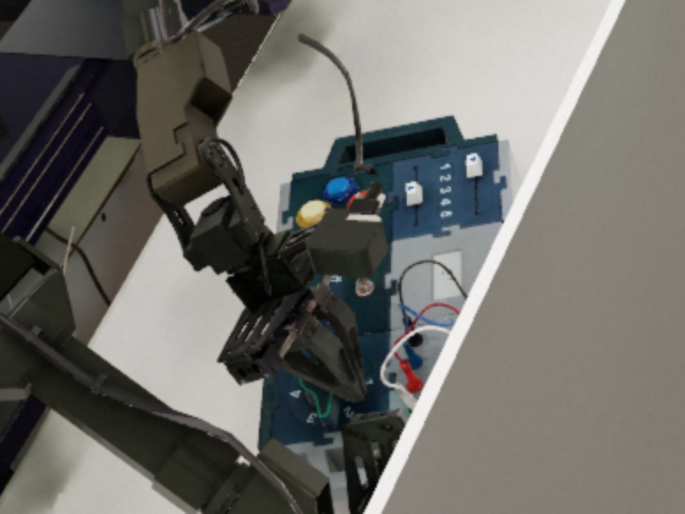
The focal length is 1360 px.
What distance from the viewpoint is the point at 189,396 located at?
49.84 inches

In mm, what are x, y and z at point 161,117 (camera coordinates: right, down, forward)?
(-130, -101, 995)

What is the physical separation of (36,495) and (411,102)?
550mm

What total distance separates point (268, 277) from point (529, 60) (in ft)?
1.757

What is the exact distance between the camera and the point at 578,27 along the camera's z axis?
1437 mm

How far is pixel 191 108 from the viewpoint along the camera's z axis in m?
0.995

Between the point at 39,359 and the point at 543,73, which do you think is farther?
the point at 543,73

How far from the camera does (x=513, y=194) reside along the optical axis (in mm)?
1204

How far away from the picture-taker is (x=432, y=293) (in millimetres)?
1151

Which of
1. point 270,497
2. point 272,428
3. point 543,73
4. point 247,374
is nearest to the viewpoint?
point 270,497

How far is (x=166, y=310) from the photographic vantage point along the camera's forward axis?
4.425ft

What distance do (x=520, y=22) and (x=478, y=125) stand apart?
0.517ft

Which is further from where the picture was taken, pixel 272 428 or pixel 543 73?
pixel 543 73

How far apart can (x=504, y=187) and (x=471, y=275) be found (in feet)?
0.332

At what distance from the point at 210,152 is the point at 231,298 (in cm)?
37.8

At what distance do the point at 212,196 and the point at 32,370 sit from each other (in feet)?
2.013

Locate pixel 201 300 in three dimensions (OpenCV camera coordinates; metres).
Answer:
(-0.137, 0.042, 1.343)

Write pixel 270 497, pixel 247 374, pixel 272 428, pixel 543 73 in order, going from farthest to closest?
pixel 543 73
pixel 272 428
pixel 247 374
pixel 270 497

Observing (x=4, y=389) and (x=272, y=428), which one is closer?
(x=4, y=389)

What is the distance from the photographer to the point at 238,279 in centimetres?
102.1

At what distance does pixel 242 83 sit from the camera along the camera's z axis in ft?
5.077

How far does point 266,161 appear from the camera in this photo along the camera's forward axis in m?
1.449

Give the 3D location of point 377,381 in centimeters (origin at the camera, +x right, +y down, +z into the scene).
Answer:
(2.9, 10.1, 110.6)
